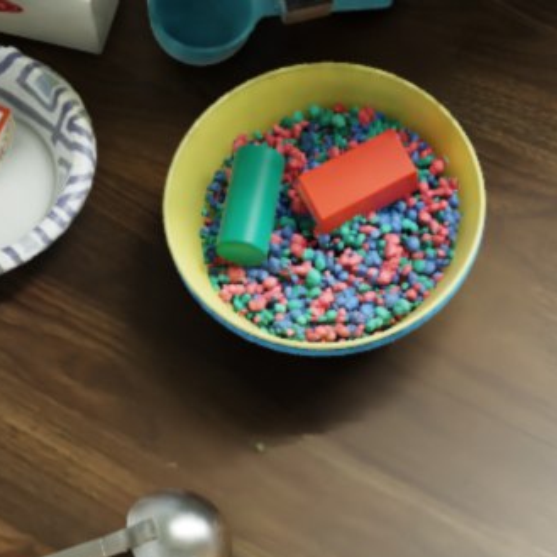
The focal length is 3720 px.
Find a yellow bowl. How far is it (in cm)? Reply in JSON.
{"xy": [181, 210], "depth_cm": 204.4}
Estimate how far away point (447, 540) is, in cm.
202.1
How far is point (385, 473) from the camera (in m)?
2.039
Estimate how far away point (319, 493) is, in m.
2.037
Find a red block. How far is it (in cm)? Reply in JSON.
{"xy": [341, 188], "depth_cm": 201.9}
